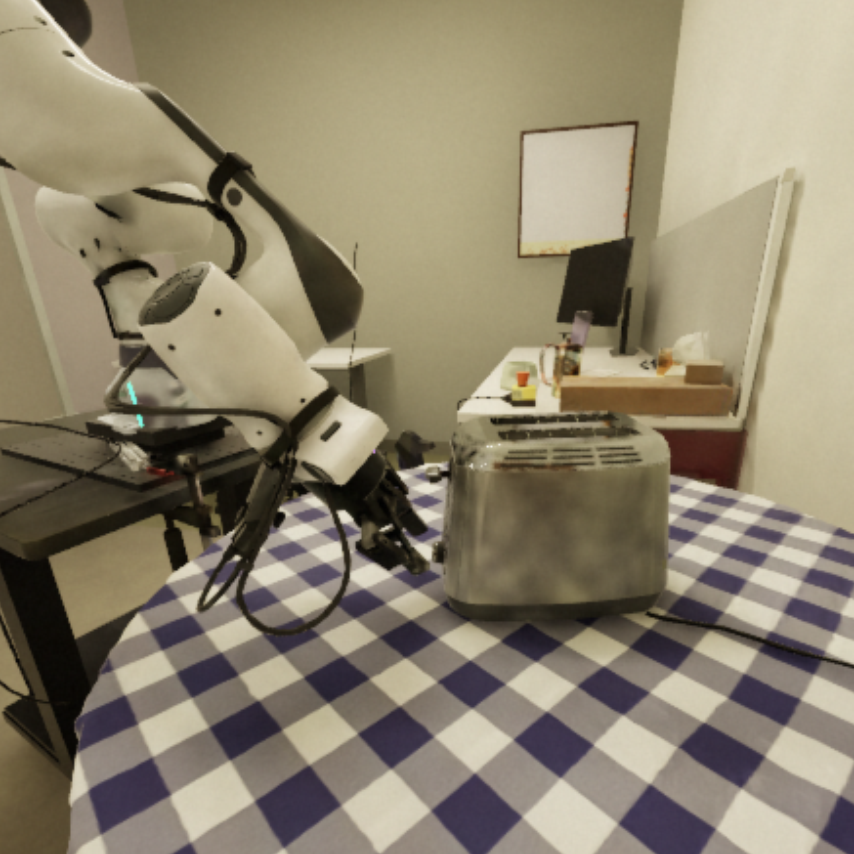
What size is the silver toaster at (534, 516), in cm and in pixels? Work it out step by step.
Actual size ≈ 22.2 cm
Edge pixels: (443, 519), (668, 512)
Size in pixels = √((668 - 443)² + (519 - 512)²) = 225 px
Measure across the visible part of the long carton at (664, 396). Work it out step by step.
Actual size ≈ 43.2 cm
Edge pixels: (560, 395), (730, 398)
Size in pixels = √((730 - 560)² + (398 - 395)²) = 170 px
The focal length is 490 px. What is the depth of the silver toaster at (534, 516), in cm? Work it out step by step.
Depth = focal length · actual size / size in pixels = 490 · 22.2 / 225 = 48.3 cm
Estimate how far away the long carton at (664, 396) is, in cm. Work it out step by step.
Depth = focal length · actual size / size in pixels = 490 · 43.2 / 170 = 124.5 cm
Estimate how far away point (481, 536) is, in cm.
47.8
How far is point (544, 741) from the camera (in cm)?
37.4
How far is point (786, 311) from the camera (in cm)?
114.0
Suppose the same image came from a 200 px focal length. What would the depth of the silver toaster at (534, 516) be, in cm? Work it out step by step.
Depth = focal length · actual size / size in pixels = 200 · 22.2 / 225 = 19.7 cm
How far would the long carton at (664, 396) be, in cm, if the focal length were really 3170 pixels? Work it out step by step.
Depth = focal length · actual size / size in pixels = 3170 · 43.2 / 170 = 805.6 cm
